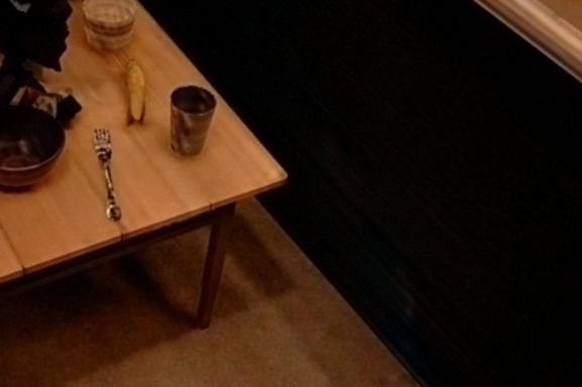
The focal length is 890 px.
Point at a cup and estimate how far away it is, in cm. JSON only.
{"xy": [189, 102], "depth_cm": 142.9}
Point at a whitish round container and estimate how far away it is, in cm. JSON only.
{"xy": [118, 19], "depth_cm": 163.9}
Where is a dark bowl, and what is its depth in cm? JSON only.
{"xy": [9, 137], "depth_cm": 138.3}
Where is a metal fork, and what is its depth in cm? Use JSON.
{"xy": [113, 212], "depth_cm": 132.7}
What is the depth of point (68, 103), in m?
1.427
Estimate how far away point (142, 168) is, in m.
1.407
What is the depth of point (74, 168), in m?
1.382
